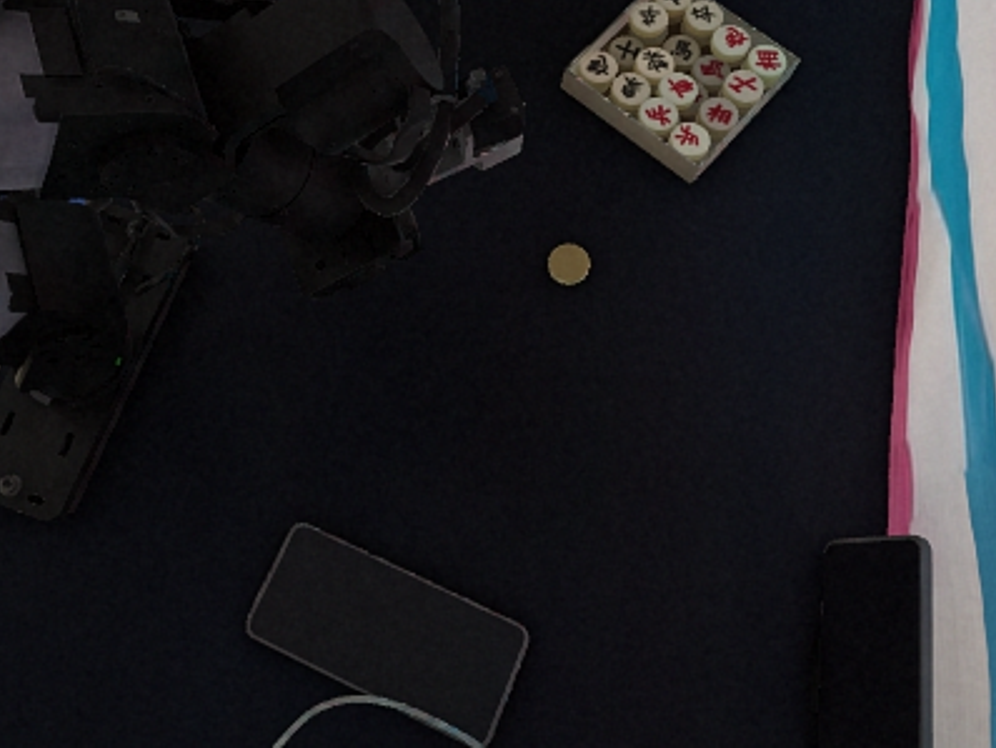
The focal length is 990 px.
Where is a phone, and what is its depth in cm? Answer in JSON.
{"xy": [414, 651], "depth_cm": 56.9}
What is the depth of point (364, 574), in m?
0.585
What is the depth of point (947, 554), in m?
0.530
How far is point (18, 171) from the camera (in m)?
0.367
